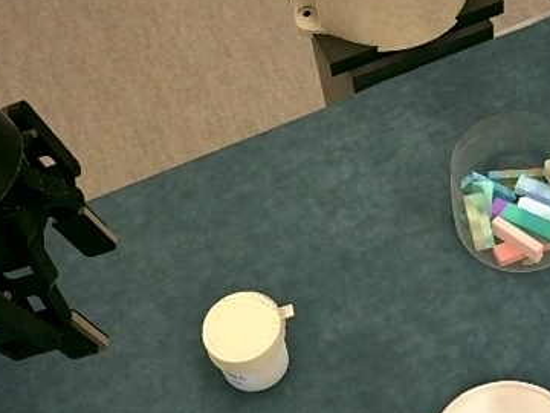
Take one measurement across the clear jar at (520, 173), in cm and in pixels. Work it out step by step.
Actual size ≈ 11.7 cm
Edge pixels: (520, 112), (520, 271)
Size in pixels = 271 − 112 = 159 px
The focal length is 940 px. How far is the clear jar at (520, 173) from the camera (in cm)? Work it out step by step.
Depth = focal length × actual size ÷ size in pixels = 940 × 11.7 ÷ 159 = 69.2 cm
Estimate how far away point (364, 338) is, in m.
0.672
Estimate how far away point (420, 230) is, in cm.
72.4
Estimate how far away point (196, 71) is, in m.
1.950
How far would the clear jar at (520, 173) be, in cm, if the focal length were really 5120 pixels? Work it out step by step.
Depth = focal length × actual size ÷ size in pixels = 5120 × 11.7 ÷ 159 = 376.8 cm
